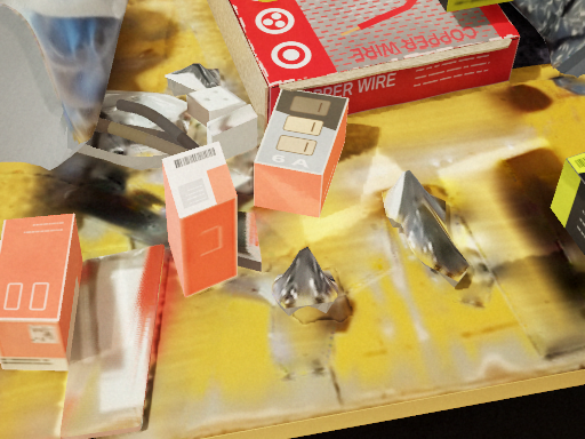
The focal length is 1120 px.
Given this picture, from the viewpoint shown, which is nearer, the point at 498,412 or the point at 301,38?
the point at 498,412

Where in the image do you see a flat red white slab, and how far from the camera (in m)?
(104, 349), 0.779 m

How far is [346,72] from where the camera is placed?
0.91 metres

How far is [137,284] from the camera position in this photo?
81.7 centimetres

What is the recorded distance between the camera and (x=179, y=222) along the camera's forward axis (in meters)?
0.76

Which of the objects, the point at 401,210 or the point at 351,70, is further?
the point at 351,70

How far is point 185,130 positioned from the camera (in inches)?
36.07

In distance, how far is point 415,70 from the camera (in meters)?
0.93

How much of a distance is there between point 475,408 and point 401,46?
30.3 centimetres

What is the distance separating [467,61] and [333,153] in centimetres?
16.4

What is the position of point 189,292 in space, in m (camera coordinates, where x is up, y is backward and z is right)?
(-0.053, -0.816, -0.075)

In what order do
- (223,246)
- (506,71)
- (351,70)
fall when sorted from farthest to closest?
(506,71) → (351,70) → (223,246)

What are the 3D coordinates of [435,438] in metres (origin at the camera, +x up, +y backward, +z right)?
(-0.167, -0.852, 0.109)

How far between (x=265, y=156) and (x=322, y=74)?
10.0 centimetres

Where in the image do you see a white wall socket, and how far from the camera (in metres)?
(225, 111), 0.897 metres

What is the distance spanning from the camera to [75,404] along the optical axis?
29.52 inches

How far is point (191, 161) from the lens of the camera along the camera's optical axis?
2.576 feet

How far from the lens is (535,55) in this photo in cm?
100.3

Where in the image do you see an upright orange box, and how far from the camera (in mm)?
(192, 238), 774 mm

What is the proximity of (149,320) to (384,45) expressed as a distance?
0.31 m
